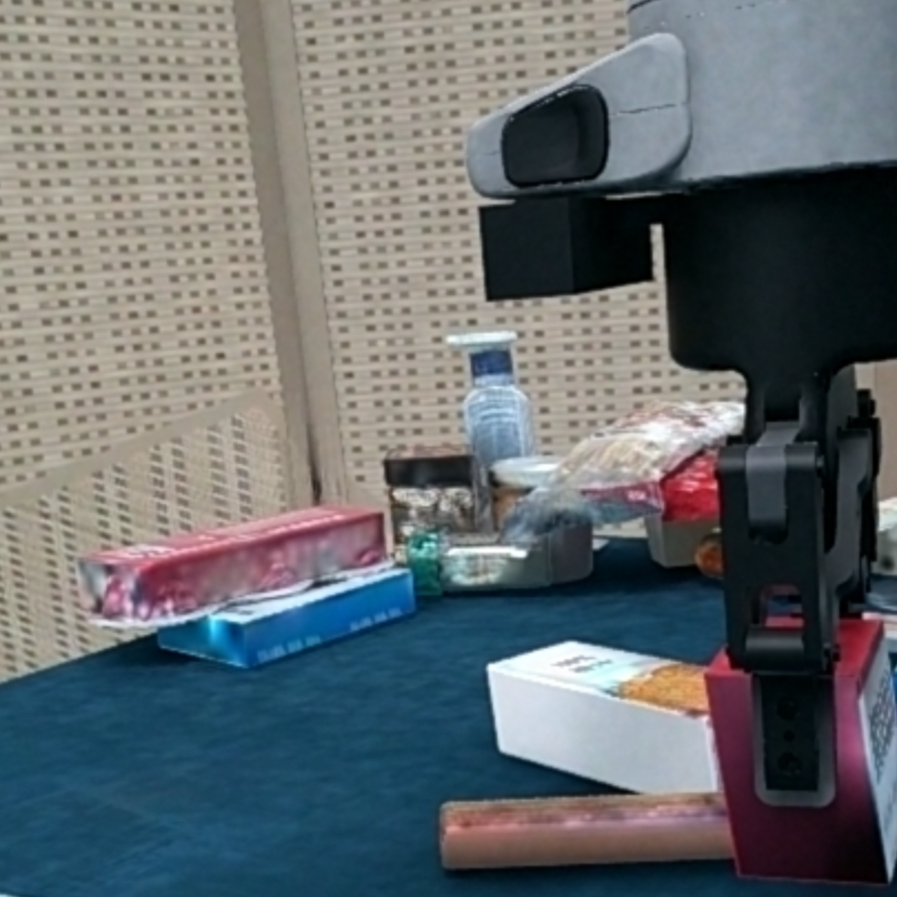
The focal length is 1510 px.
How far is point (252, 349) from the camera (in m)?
1.686
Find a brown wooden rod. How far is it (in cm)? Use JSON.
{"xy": [467, 844], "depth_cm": 53.5}
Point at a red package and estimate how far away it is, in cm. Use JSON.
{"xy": [260, 551], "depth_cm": 89.6}
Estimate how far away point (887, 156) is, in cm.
37.4
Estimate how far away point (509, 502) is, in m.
1.003
